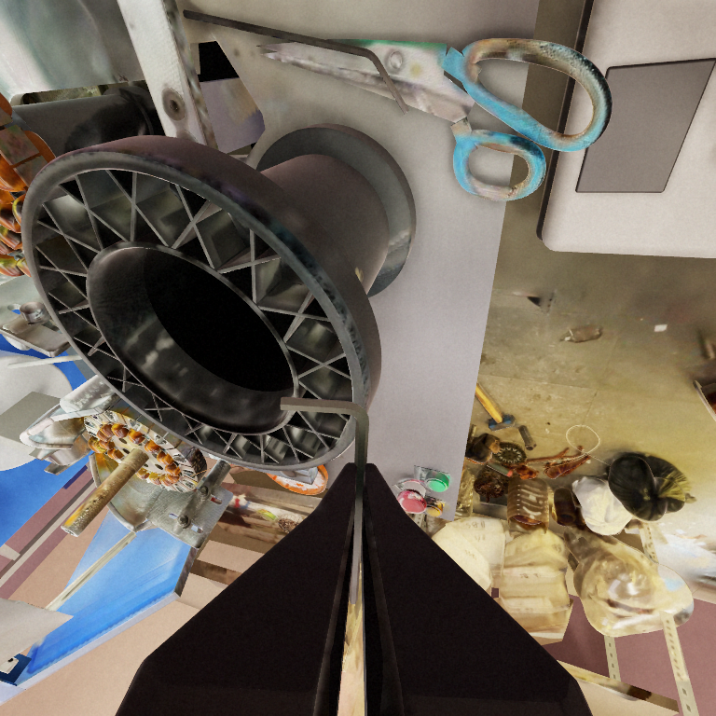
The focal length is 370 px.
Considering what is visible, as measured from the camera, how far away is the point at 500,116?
0.213m

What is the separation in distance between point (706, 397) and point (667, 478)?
0.502 meters

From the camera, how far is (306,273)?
116mm

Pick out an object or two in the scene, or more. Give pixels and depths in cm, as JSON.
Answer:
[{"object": "red button", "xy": [412, 504], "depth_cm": 46.4}, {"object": "black round spool", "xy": [208, 309], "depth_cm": 23.1}, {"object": "black bag", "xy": [645, 499], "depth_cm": 131.2}, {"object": "blue handled scissors", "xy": [431, 91], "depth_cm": 21.9}]

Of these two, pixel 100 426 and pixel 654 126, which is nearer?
pixel 100 426

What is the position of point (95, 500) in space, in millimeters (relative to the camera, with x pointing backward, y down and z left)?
(-335, 128, 237)

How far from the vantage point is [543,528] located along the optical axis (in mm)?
1541

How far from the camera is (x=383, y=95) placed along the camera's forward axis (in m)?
0.228

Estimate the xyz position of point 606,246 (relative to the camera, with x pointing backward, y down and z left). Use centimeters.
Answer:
(-79.3, -23.7, -53.0)

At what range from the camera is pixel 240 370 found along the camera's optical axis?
225mm

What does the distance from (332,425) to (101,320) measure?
0.117m

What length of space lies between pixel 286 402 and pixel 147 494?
0.436m

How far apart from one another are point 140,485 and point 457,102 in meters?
0.486

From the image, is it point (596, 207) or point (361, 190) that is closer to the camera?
point (361, 190)

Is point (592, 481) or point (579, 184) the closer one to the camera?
point (579, 184)

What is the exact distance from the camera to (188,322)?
0.717 ft

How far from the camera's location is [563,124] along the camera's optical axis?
2.500ft

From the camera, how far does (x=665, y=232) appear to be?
0.743m
